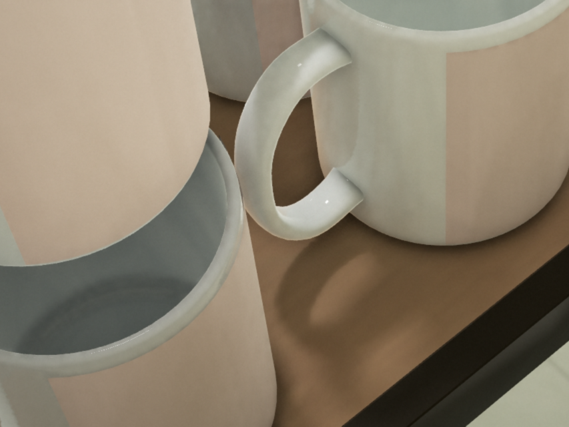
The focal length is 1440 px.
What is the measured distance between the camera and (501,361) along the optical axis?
0.43 m

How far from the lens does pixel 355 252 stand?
448 millimetres

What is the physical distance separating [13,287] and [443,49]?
0.14m

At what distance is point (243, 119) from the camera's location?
0.39m

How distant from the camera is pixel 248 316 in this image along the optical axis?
0.36 meters

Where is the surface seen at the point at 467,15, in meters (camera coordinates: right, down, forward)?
(0.060, -0.065, 0.471)

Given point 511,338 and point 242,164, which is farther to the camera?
point 511,338

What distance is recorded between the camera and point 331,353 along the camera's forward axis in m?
0.43

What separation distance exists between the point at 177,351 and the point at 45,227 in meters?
0.04

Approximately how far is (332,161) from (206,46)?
0.06 meters

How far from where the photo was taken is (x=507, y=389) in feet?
1.47

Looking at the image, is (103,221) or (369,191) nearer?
(103,221)

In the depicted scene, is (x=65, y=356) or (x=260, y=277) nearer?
(x=65, y=356)

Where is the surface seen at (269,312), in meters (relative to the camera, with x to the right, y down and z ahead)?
(-0.005, 0.030, 0.438)

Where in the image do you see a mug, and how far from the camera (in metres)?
(425, 159), 0.408 metres

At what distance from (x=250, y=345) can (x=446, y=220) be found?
3.58 inches

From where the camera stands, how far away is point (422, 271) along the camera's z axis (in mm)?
442

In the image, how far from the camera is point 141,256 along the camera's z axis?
0.43m
